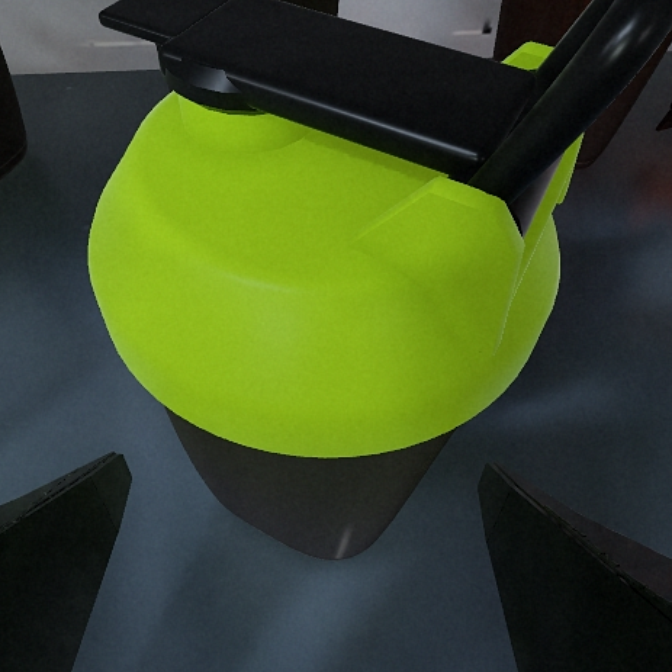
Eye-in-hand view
**Question:** From the camera's viewpoint, is point column 444, row 267 closer in than point column 511, row 543? (Y/N)
**Answer:** Y

**Question:** What distance is point column 215, row 259 from the camera at, in inches?
**Answer:** 3.2

**Question:** Which of point column 543, row 131 and point column 291, row 169 is at the front, depth-wise?
**Answer:** point column 543, row 131

